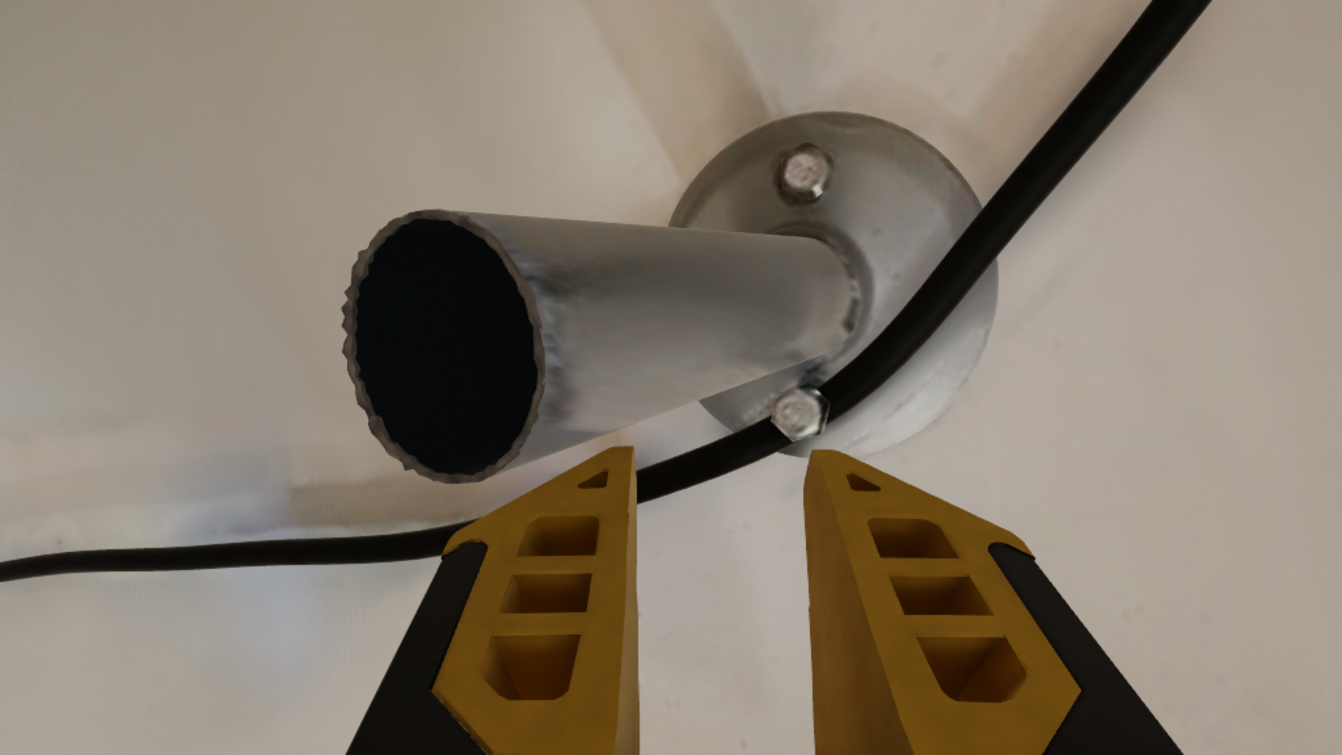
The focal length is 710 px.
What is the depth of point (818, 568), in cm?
11.9
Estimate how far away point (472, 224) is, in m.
0.061
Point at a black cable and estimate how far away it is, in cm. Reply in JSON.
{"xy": [1111, 81], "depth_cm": 12.2}
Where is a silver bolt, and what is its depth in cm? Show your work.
Location: (800, 422)
Opposite edges: (779, 390), (822, 433)
Span in the image = √((822 − 779)² + (433 − 390)²) = 61 px
True span ≈ 1.2 cm
Depth = focal length × true span ÷ span in the image = 710 × 1.2 ÷ 61 = 14.0 cm
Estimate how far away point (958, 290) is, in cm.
13.5
